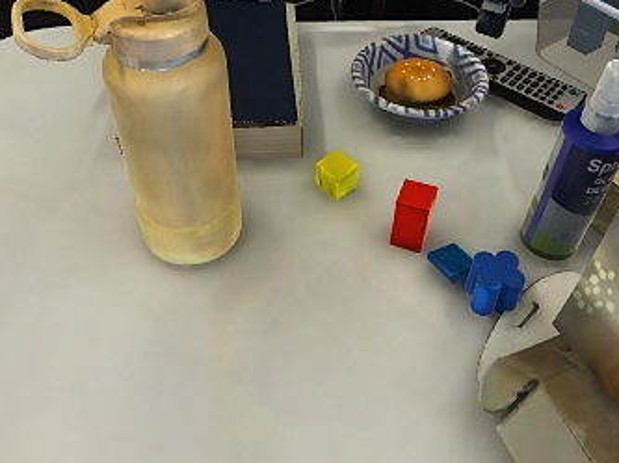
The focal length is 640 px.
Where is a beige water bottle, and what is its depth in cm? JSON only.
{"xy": [199, 179], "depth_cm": 50.2}
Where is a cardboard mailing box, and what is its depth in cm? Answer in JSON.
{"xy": [564, 423], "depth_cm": 40.9}
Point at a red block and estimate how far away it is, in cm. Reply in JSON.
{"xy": [413, 196], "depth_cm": 54.6}
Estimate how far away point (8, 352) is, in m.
0.513
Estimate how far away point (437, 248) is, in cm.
57.9
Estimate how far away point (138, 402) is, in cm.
48.0
